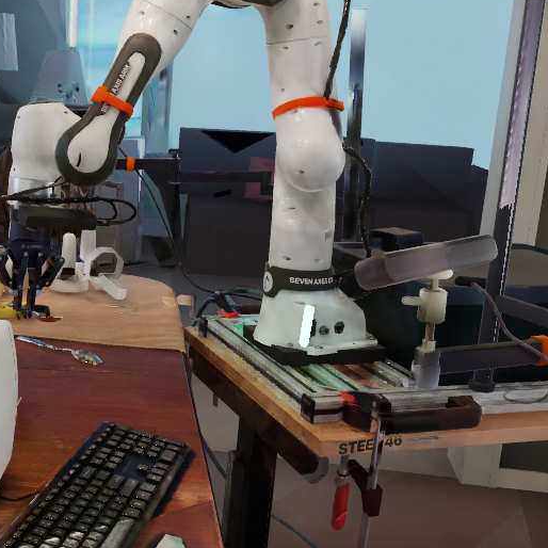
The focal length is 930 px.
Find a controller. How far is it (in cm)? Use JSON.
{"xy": [116, 287], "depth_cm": 209.6}
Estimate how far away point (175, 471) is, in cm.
122.1
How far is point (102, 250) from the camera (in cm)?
215.2
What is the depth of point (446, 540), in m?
2.75
